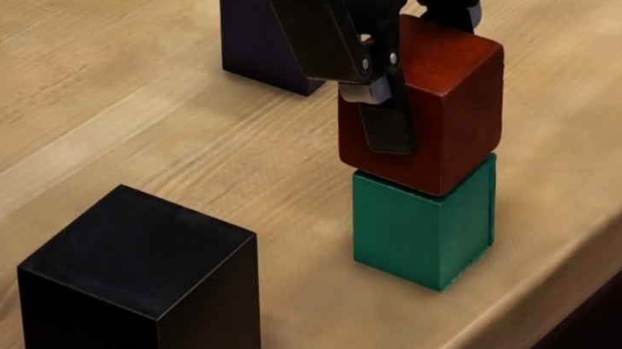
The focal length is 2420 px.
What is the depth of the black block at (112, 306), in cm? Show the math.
Real size ≈ 9.3 cm
Edge pixels: (20, 306), (259, 306)
Size in the image = 259 − 20 = 239 px
Depth = focal length × real size ÷ size in the image = 2420 × 9.3 ÷ 239 = 94.2 cm
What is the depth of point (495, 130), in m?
1.014
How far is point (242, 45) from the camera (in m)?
1.152
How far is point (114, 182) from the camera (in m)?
1.084
